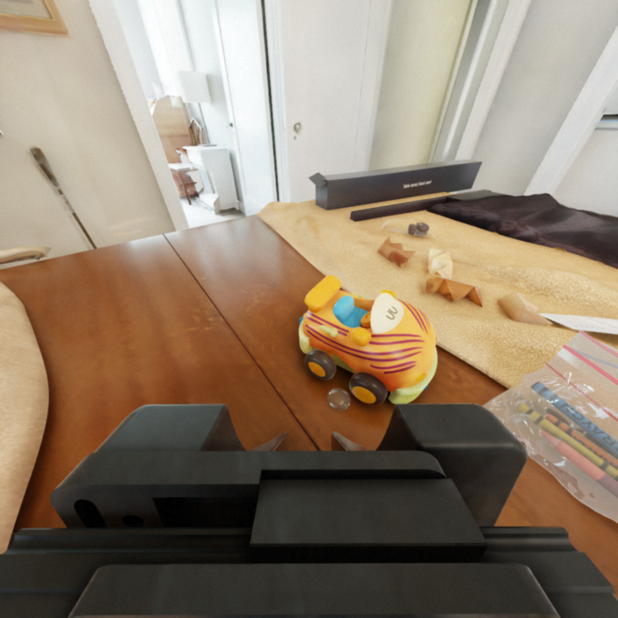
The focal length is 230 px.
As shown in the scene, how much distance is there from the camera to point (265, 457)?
3.6cm

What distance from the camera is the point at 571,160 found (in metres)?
1.182

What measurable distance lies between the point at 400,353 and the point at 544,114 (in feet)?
5.962

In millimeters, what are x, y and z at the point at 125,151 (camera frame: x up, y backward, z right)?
(880, -1265, -1021)

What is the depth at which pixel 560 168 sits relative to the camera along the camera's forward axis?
3.838 ft

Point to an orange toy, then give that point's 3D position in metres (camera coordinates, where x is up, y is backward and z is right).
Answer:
(393, 340), at (-0.023, -0.164, 0.061)

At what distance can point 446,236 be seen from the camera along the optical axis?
0.434 m

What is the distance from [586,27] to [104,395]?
203.2 centimetres

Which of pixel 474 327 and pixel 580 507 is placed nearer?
pixel 580 507

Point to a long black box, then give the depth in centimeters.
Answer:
[380, 186], 58.8 centimeters

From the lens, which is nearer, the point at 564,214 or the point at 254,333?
the point at 254,333

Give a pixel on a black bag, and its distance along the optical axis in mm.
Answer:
(519, 221), 418 mm

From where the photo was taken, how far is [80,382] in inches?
8.04

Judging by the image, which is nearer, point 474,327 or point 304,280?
point 474,327

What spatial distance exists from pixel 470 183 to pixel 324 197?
0.539m

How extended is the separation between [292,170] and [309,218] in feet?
4.969

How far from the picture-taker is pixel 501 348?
219mm

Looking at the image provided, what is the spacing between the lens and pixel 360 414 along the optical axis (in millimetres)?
181

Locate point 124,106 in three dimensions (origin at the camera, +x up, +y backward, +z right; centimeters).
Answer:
(105.2, -117.9, -96.1)

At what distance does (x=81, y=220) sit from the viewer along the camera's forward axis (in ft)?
4.281
